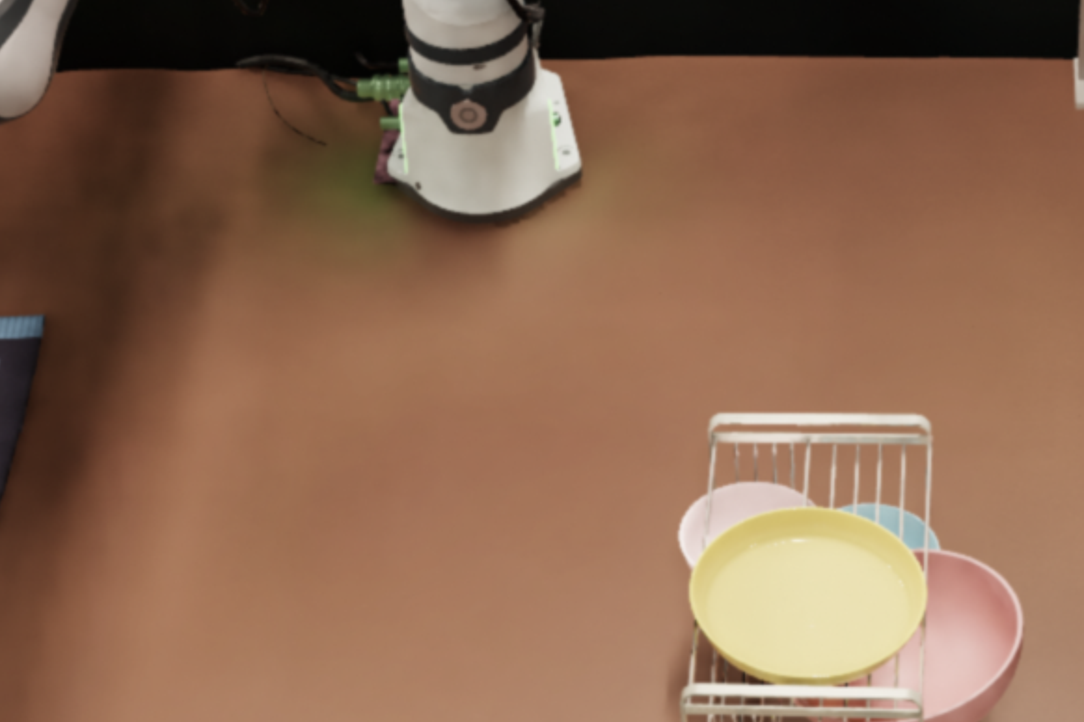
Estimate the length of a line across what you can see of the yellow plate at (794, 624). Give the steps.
Actual size ≈ 18.4 cm
Opposite edges: (689, 596), (927, 596)
Apparent size = 927 - 689 = 238 px
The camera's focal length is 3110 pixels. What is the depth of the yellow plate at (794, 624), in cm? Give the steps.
Distance from the camera = focal length × actual size / apparent size = 3110 × 18.4 / 238 = 240.4 cm
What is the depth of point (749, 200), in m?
3.02
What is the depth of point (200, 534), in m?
2.72
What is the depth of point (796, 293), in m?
2.92
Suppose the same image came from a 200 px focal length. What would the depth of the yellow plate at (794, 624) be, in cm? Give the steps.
Distance from the camera = focal length × actual size / apparent size = 200 × 18.4 / 238 = 15.5 cm
